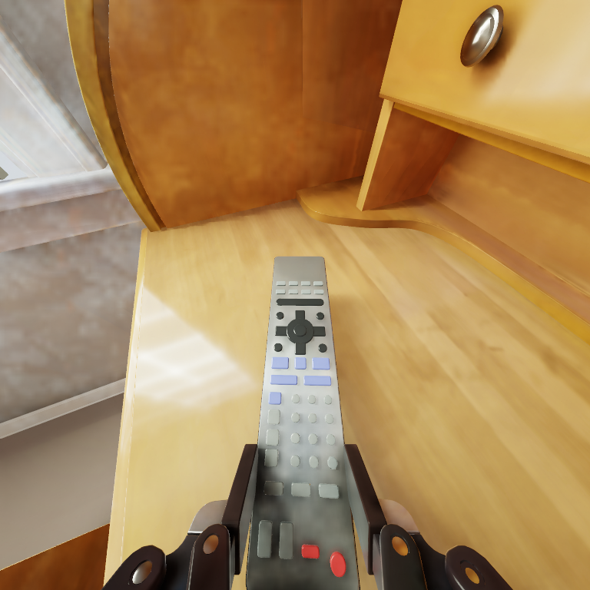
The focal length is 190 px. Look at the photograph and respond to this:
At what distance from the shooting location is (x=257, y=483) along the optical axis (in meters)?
0.102

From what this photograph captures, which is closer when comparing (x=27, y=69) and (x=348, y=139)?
(x=27, y=69)

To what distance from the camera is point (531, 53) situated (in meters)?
0.109

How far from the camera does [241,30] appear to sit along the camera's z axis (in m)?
0.204

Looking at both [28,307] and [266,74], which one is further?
[28,307]

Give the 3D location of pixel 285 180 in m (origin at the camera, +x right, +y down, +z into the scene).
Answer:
(-0.017, -0.206, 0.341)

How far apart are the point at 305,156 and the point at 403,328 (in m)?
0.312

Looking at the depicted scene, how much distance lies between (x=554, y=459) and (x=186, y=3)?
1.673 ft

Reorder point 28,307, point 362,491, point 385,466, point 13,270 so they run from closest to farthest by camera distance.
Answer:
1. point 362,491
2. point 385,466
3. point 13,270
4. point 28,307

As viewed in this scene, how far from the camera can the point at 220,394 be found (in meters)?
0.180

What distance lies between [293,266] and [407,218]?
23.6cm

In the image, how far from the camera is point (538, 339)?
204 mm

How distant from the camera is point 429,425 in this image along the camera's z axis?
163mm

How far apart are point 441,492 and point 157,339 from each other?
28.8 centimetres

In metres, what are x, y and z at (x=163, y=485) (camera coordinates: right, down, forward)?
(-0.100, 0.145, 0.145)

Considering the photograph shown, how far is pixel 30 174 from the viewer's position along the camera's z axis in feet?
0.872

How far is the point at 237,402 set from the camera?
0.176 metres
